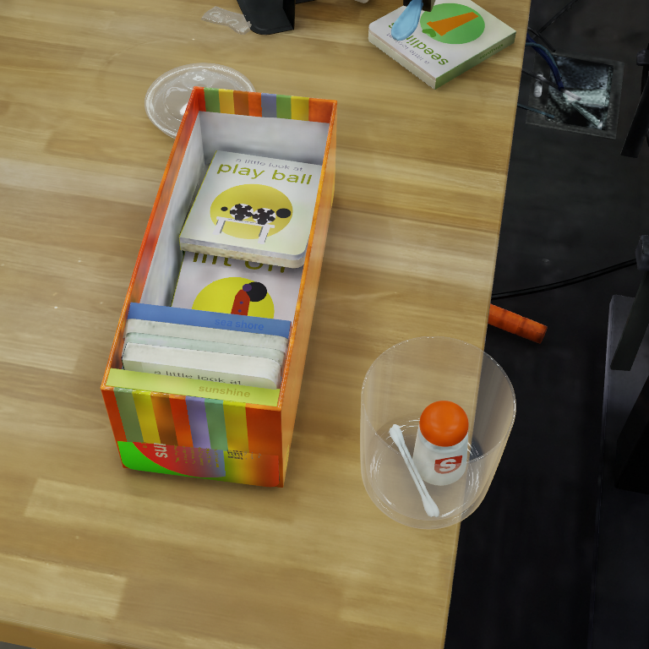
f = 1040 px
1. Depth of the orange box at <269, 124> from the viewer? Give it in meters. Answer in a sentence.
The depth is 0.775m.
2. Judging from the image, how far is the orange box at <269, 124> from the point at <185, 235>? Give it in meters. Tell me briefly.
Looks like 0.109m.
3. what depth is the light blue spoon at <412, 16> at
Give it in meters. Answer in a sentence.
It's 0.812m away.
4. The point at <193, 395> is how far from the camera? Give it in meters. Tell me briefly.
About 0.600m from the camera.
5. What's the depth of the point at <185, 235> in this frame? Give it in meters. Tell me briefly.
Looks like 0.738m.
